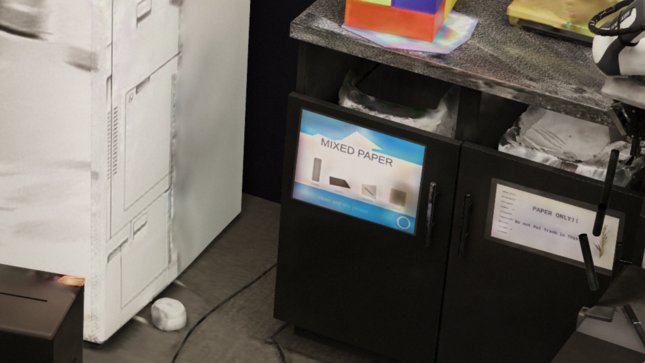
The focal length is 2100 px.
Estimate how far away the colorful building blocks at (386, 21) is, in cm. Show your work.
Physical size ≈ 20.7 cm
Endpoints: (344, 21), (443, 21)
Apparent size = 443 - 344 = 99 px
Depth = focal length * physical size / apparent size = 2100 * 20.7 / 99 = 439.1 cm
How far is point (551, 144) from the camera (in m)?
4.41
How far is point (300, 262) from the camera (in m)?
4.70
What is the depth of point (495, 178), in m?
4.37
